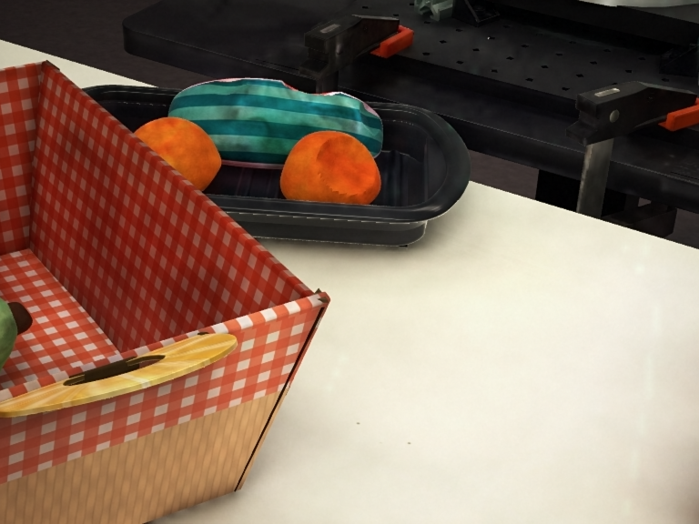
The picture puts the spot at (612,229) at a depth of 29.4 inches.
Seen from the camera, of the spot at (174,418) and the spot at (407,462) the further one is the spot at (407,462).
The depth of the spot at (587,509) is 20.9 inches.
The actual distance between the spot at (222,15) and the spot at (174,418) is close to 21.4 inches.
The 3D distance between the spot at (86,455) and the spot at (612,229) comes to 15.2 inches.
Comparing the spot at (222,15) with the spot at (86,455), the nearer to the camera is the spot at (86,455).
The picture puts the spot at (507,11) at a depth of 37.6 inches.
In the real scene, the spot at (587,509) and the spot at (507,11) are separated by 20.1 inches, point to point.
